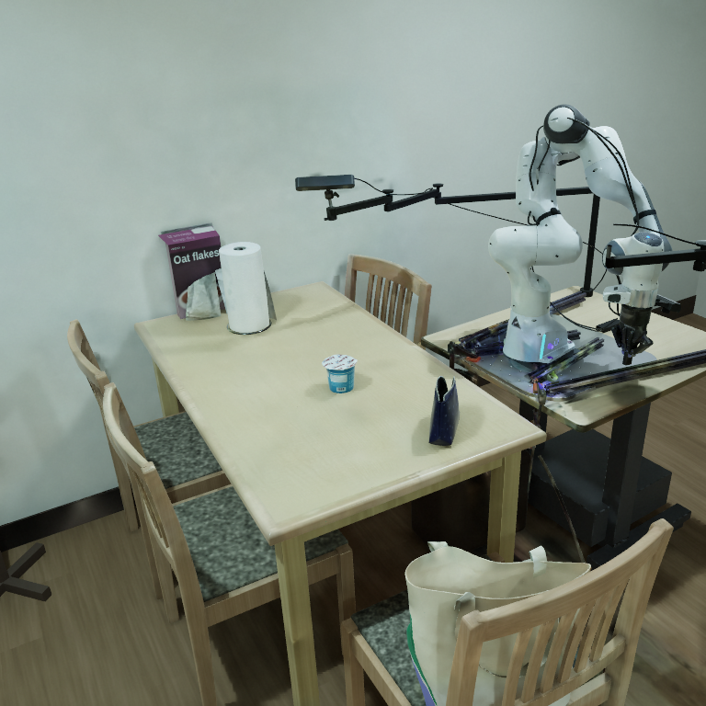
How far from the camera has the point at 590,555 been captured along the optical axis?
235.7 cm

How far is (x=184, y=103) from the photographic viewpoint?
7.737ft

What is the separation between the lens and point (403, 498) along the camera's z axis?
172.5 cm

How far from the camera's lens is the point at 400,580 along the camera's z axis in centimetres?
240.3

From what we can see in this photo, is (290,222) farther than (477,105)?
No

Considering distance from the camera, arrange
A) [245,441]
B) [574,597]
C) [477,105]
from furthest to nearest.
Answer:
1. [477,105]
2. [245,441]
3. [574,597]

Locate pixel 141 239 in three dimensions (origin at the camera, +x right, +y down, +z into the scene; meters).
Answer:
(-0.734, -0.393, 2.454)

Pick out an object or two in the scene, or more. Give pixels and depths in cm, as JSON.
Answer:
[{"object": "paper towel roll", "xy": [241, 301], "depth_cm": 235.7}, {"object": "dark blue pouch", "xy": [441, 409], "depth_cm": 171.9}, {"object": "purple carton", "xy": [201, 256], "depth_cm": 250.6}, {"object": "silvery-gray bag", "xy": [199, 301], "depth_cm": 252.0}, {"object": "chair", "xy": [240, 576], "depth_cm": 186.0}]

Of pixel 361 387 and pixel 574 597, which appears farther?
pixel 361 387

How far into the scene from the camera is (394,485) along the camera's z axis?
5.345 feet

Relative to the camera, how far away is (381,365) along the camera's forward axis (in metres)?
2.17

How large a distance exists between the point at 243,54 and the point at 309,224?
2.155 feet

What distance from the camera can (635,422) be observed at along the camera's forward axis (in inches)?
85.66

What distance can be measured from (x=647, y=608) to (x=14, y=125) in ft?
8.09

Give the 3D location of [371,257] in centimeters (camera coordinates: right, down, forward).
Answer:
(7.3, -36.9, 275.0)

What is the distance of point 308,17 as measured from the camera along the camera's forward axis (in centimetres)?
245.6

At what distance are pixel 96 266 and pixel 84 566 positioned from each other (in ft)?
3.51

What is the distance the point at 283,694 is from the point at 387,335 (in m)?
1.13
